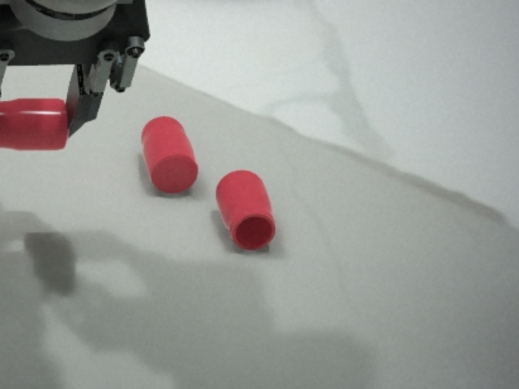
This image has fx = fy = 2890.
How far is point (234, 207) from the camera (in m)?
1.544
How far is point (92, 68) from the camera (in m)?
1.450
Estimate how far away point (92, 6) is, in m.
1.348
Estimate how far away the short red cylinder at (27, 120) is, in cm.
147.2
